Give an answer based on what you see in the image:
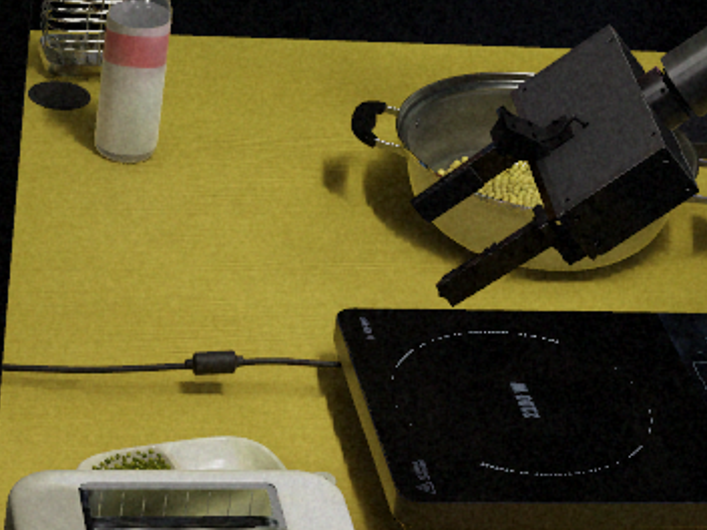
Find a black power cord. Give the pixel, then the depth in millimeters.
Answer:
(221, 366), 2395 millimeters

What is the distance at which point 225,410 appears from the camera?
2.40 m

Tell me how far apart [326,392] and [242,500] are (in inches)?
17.29

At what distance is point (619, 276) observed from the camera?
2679mm

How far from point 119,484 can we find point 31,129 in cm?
85.5

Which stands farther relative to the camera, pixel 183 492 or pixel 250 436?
pixel 250 436

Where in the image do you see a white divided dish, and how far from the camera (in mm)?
(187, 452), 2310 mm

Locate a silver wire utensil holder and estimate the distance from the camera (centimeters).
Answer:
(79, 61), 290.8 centimeters

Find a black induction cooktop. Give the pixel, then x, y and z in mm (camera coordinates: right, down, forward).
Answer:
[691, 444], at (268, 142, 2338)

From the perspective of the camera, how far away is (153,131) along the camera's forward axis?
274.2 cm

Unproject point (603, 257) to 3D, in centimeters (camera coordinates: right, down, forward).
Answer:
(22.4, -0.6, 264.7)

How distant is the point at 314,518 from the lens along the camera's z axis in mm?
1978

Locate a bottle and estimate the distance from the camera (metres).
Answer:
(131,129), 2.726 metres

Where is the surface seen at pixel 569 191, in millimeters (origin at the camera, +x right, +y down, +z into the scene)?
(138, -47, 1878)

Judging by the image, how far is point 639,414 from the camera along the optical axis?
2368 millimetres

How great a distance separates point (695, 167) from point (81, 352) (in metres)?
0.61

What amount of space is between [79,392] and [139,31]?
0.43 meters

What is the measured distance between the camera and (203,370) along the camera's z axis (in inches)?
94.25

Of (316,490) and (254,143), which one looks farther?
(254,143)

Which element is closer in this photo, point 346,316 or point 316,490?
point 316,490

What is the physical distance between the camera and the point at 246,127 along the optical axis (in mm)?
2844

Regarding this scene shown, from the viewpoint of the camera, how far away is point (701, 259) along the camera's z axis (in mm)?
2725
